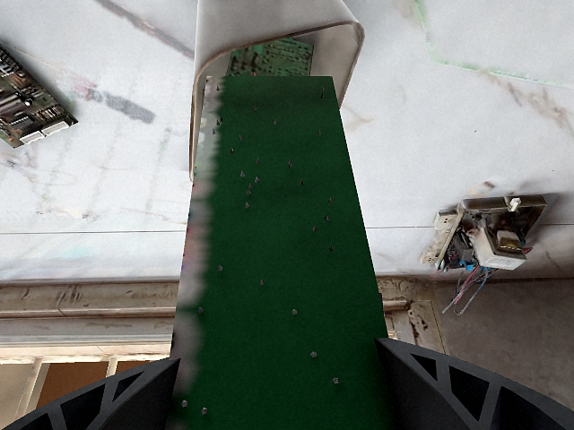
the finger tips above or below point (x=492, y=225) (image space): below
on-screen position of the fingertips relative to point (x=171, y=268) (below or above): below
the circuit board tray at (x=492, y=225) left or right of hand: right
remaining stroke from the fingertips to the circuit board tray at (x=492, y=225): 0.28 m
